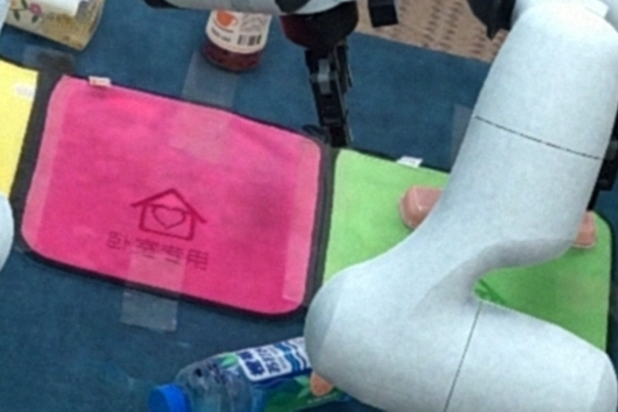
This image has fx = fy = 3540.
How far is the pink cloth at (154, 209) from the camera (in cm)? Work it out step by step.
Real size ≈ 29.1 cm
Edge pixels: (27, 181), (317, 245)
Size in the image = sqrt((317 - 27)^2 + (245 - 181)^2) = 297 px
Distance from the camera = focal length * real size / size in the image = 3540 * 29.1 / 297 = 346.8 cm
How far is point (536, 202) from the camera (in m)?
2.79
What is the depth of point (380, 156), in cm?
361.6
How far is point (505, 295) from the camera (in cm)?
347.9
